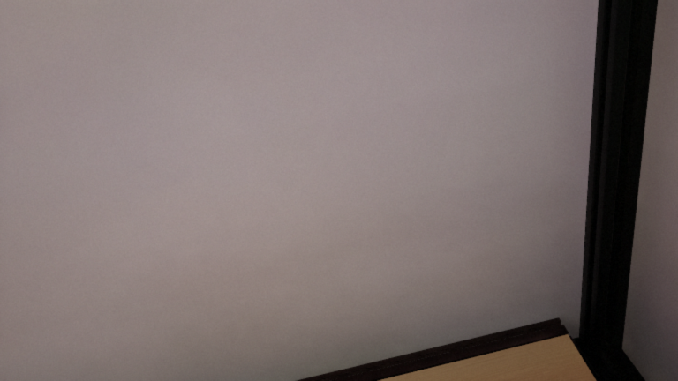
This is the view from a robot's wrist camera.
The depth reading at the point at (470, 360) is 614 mm.
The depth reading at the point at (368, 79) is 519 mm.
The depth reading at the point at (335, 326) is 632 mm.
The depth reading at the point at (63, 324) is 578 mm.
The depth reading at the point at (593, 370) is 616 mm.
